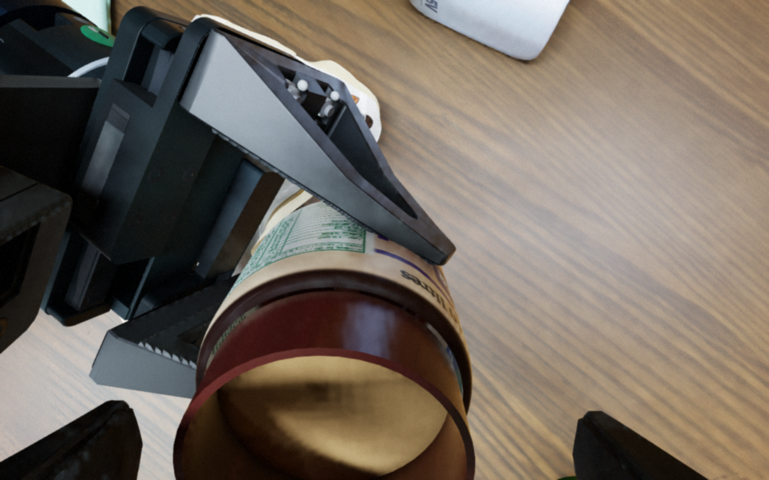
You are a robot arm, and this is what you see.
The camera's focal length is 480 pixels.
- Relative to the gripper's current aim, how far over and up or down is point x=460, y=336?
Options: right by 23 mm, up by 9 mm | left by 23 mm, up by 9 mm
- right by 23 mm, up by 9 mm
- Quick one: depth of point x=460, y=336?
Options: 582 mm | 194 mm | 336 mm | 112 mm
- 112 mm
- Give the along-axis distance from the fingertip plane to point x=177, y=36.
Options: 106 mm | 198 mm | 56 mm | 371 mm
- 56 mm
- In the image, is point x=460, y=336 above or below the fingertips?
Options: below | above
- above
